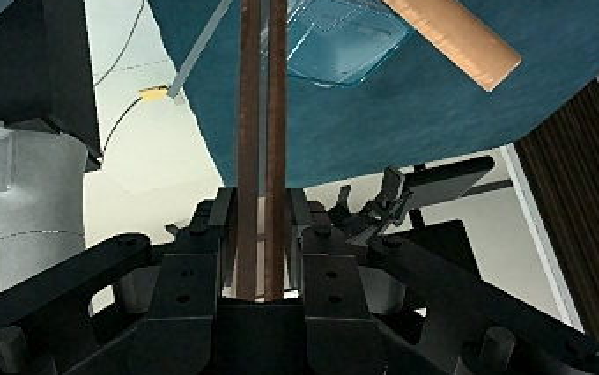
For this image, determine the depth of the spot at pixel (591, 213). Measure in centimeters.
About 106.8 cm.
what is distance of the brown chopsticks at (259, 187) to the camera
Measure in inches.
6.4 in, roughly.
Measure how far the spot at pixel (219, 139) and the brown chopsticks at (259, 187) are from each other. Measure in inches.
It comes to 22.1 in.
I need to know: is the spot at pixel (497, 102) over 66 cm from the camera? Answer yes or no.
yes
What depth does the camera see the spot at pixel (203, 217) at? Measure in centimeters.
Somewhere near 13.6 cm.
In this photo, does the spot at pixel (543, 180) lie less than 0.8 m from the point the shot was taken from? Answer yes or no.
no
